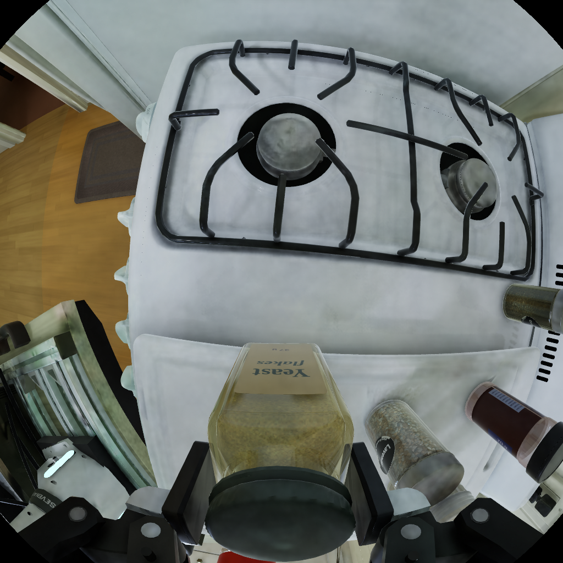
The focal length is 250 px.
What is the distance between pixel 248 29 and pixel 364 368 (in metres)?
0.404

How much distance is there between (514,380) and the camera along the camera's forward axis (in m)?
0.185

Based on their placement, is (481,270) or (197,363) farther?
(481,270)

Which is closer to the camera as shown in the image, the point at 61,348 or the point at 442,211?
the point at 442,211

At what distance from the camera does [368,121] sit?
0.227 metres

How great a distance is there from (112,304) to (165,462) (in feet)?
4.149

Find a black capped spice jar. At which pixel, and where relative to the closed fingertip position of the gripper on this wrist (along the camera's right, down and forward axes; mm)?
[496,404], offset (193, 41, 66)

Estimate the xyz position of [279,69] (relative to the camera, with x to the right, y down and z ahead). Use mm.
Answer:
(-3, -243, 217)

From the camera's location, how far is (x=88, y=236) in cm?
113.8

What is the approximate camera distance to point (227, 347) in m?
0.183

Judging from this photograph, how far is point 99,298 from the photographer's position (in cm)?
116.3

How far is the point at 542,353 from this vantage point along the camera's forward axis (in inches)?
7.77

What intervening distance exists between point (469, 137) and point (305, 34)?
0.252m

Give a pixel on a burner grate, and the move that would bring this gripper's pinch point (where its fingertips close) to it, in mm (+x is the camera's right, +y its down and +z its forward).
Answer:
[345, 242], offset (51, -100, 111)

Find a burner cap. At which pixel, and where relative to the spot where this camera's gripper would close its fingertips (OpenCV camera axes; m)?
(293, 137), offset (0.012, -0.207, 0.132)

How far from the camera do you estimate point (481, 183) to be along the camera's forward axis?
21.6cm

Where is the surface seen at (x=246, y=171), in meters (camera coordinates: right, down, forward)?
(-0.034, -0.107, 0.229)

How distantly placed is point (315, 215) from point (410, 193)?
9.3 centimetres

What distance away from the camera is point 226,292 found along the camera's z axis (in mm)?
215

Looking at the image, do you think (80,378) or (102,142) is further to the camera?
(102,142)
